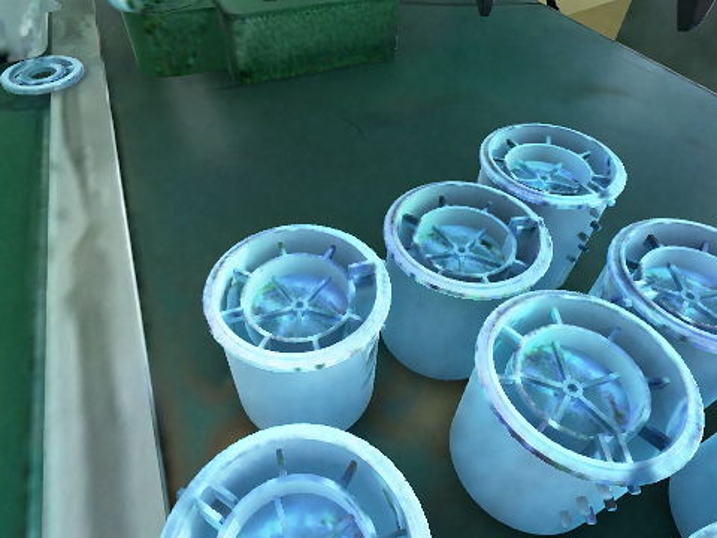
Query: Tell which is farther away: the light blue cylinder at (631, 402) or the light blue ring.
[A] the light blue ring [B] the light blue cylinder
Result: A
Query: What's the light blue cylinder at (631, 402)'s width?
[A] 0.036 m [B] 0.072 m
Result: B
